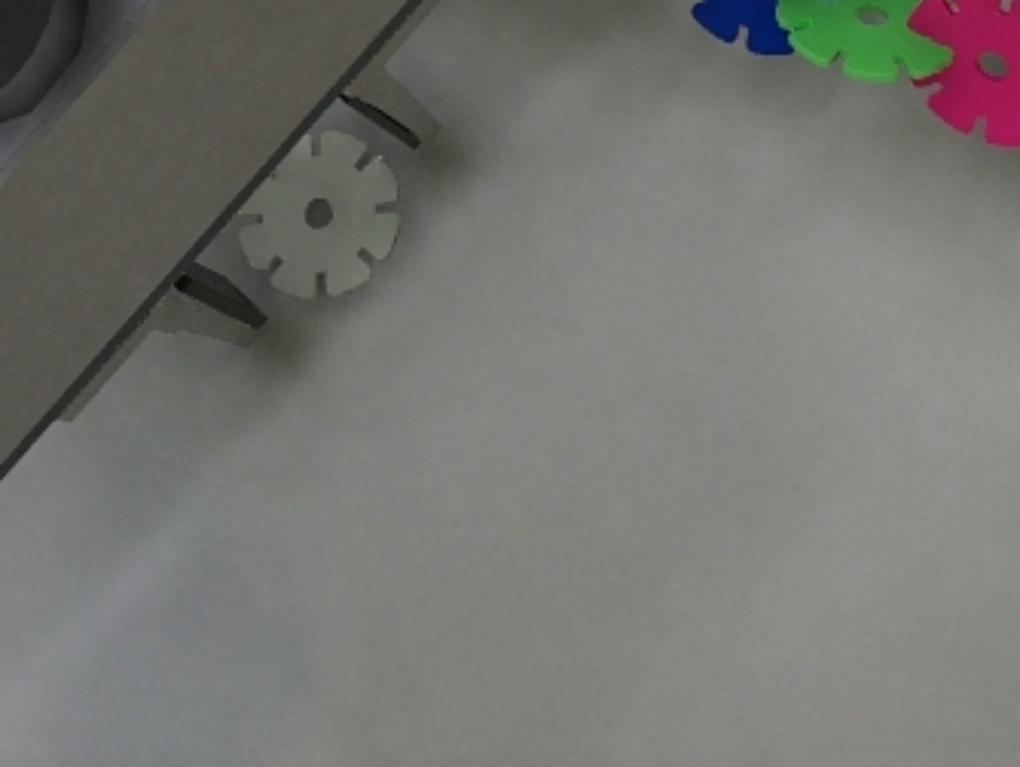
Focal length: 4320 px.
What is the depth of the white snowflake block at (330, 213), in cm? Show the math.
Physical span ~ 3.2 cm
Opposite edges: (271, 280), (381, 157)
Span in pixels = sqrt((381 - 271)**2 + (280 - 157)**2) = 165 px
Distance from the camera = focal length * physical span / span in pixels = 4320 * 3.2 / 165 = 83.8 cm
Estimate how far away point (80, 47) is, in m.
0.653
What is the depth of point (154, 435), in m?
0.831
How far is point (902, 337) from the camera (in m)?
0.794
